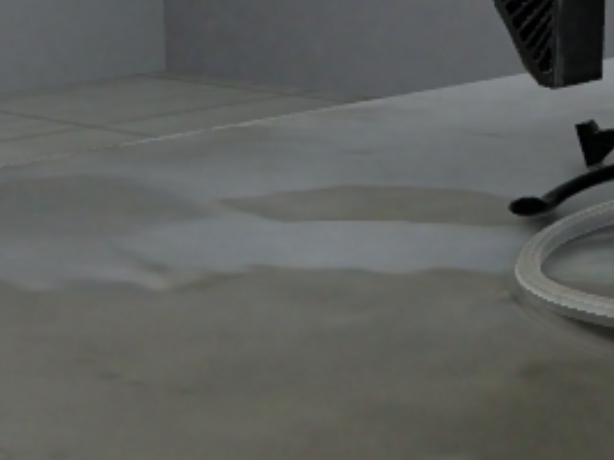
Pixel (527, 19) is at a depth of 0.432m.
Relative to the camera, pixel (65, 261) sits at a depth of 0.388m.
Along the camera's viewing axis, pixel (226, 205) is 0.443m out.
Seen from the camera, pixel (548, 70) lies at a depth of 0.435m.
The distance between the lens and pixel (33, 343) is 0.325m.
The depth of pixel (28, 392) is 0.297m.
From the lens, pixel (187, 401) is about 0.292m away.
